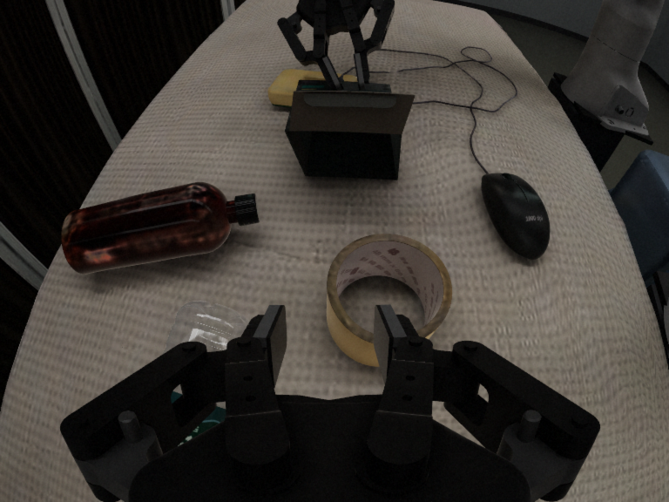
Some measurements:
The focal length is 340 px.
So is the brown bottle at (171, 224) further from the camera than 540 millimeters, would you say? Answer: Nope
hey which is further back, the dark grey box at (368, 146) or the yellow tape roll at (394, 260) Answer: The dark grey box
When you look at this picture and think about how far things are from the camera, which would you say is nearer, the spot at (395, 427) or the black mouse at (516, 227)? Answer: The spot at (395, 427)
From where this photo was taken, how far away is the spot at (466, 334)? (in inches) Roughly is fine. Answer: 11 inches
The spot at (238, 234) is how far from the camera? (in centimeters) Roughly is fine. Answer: 33 centimeters
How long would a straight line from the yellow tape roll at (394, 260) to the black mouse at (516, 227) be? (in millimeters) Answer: 131 millimeters
